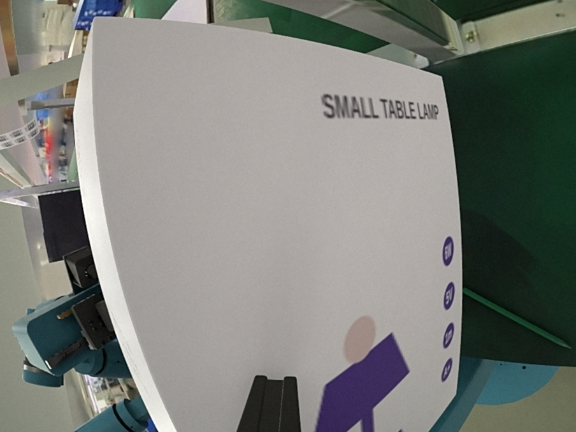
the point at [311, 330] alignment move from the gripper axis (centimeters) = right: 1.2, then up: 1.6
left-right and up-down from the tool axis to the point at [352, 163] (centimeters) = right: 2.9, then up: 7.8
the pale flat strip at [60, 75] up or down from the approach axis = up
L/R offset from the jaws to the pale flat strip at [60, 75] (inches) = left: 11.7
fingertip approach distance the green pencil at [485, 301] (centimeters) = 24.1
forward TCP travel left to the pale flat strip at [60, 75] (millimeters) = 237
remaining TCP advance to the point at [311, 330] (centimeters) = 2.3
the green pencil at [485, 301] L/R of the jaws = right
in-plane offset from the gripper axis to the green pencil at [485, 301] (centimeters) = right: 23.4, then down: 9.7
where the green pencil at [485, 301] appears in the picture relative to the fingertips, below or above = above
